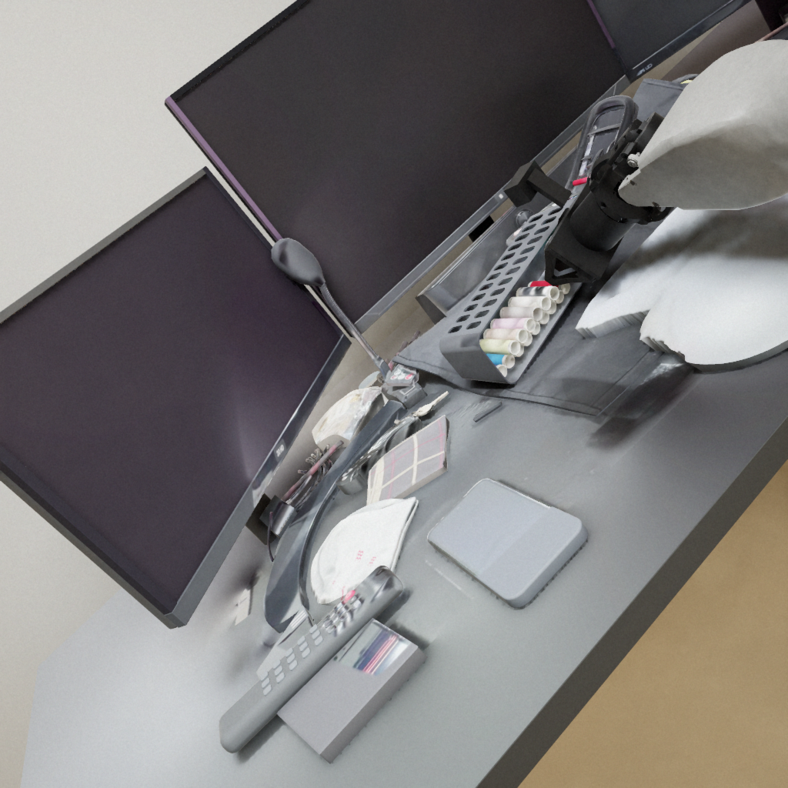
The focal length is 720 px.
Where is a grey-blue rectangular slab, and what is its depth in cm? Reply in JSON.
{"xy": [541, 535], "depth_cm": 56.5}
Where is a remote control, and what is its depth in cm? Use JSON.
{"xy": [319, 652], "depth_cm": 61.2}
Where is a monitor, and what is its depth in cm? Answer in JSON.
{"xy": [106, 406], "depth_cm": 68.1}
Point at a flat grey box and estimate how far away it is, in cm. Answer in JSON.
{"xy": [370, 686], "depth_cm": 55.4}
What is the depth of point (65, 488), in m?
0.62
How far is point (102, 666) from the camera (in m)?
0.96
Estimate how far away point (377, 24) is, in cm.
99.9
